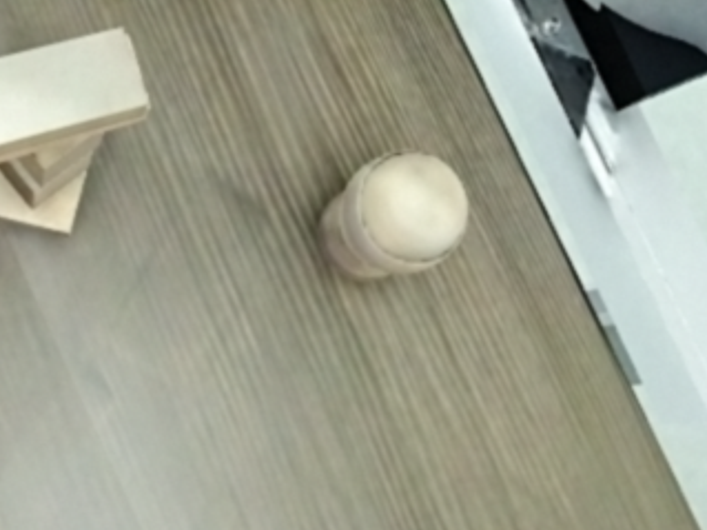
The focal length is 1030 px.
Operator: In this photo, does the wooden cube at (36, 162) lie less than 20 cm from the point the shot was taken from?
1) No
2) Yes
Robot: 1
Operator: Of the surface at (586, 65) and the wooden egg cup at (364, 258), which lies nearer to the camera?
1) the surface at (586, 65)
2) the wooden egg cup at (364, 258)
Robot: 2
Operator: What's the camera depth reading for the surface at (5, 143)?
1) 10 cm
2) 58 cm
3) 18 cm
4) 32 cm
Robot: 4
